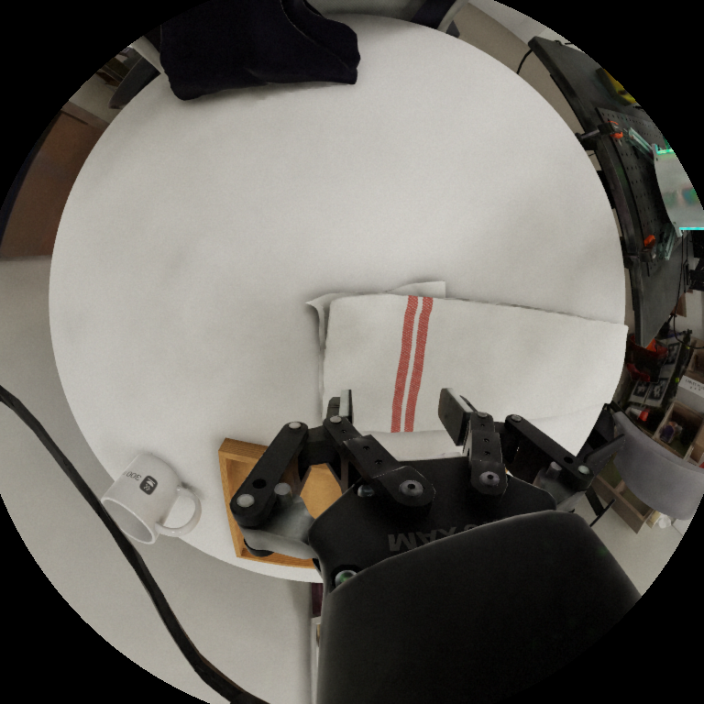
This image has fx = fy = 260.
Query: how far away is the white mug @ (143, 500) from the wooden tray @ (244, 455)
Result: The distance is about 14.5 centimeters.
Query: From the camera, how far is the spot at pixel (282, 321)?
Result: Depth: 22.8 centimeters.
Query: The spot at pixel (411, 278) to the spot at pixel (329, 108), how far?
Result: About 19.0 centimeters.
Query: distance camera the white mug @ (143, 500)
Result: That's 19.2 centimeters.
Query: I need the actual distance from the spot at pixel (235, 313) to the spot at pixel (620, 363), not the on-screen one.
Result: Straight line: 54.7 centimeters.
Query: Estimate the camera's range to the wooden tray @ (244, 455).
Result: Roughly 23.8 centimeters from the viewpoint.
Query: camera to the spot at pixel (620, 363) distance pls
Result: 26.4 centimeters from the camera.
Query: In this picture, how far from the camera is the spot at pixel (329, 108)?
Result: Close to 17.2 centimeters.
